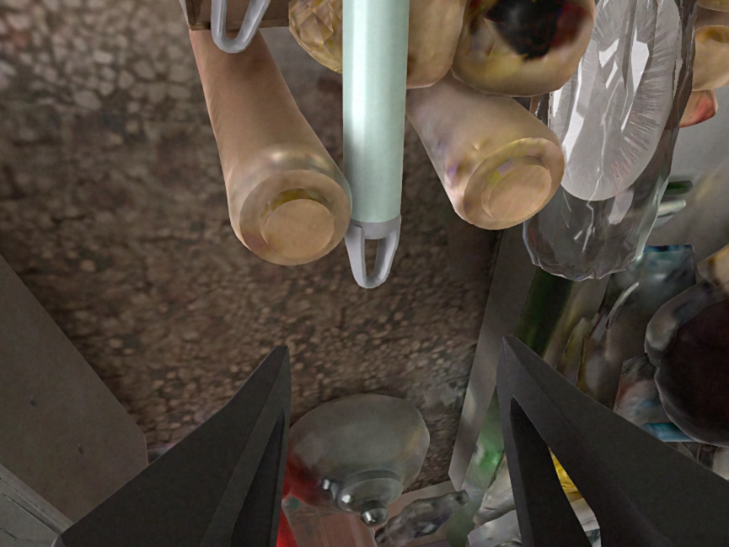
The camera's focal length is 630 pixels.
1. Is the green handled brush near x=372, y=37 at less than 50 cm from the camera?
Yes.
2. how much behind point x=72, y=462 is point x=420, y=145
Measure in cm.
About 11.9 cm.
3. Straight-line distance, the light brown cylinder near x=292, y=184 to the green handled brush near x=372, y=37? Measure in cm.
About 6.2 cm.
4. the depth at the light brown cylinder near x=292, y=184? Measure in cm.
About 24.4 cm.
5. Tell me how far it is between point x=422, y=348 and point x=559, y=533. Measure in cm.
About 77.3 cm.
